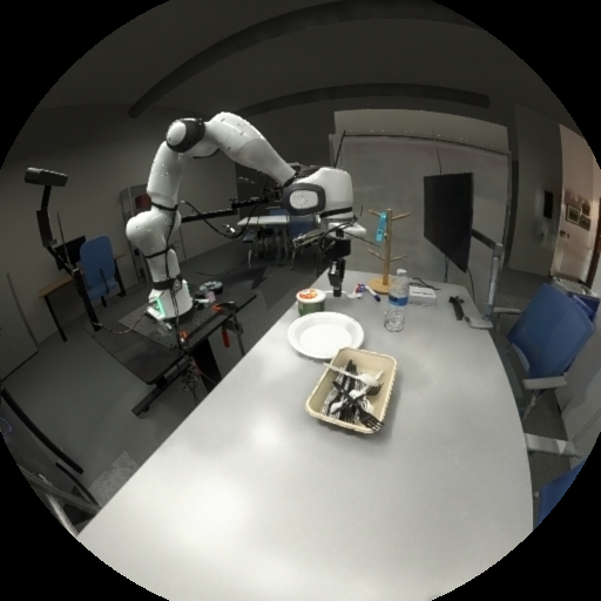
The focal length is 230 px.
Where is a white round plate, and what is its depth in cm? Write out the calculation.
Location: (329, 328)
Edges: (287, 335), (363, 335)
Size in pixels = 363 - 287 = 76 px
True size ≈ 21.8 cm
Distance = focal length × true size / size in pixels = 230 × 21.8 / 76 = 66.0 cm
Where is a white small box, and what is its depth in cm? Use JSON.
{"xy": [427, 294], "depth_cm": 82.1}
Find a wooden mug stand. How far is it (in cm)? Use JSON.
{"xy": [378, 284], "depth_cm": 97.4}
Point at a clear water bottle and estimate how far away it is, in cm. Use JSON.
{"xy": [396, 324], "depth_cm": 64.7}
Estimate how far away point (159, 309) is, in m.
0.74
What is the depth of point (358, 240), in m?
1.63
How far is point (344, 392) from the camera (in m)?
0.44
